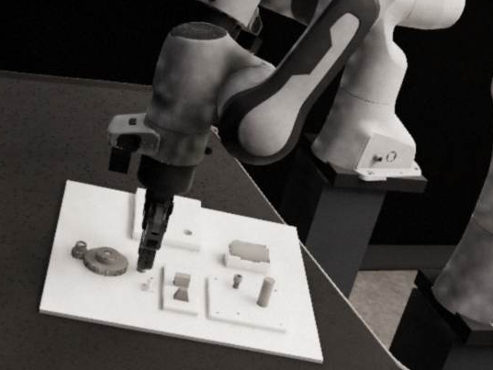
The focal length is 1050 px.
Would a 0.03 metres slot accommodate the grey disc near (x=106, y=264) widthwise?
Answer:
no
